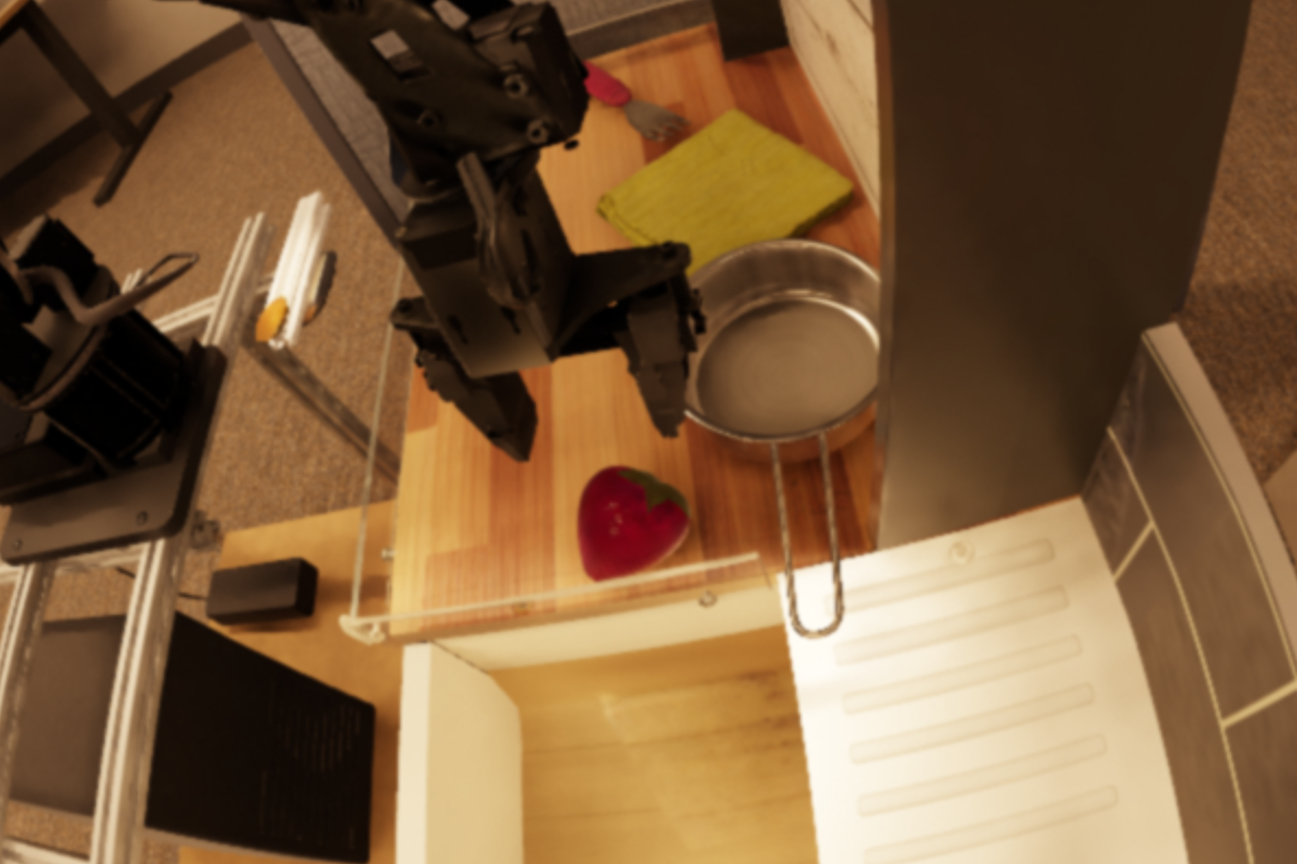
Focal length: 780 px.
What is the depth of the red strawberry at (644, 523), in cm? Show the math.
True size ≈ 3.9 cm
Edges: (577, 523), (688, 523)
Apparent size = 688 − 577 = 111 px
Distance = focal length × true size / apparent size = 780 × 3.9 / 111 = 27.4 cm
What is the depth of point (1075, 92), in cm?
11.4
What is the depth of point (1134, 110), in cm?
11.5
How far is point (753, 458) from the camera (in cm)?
29.1
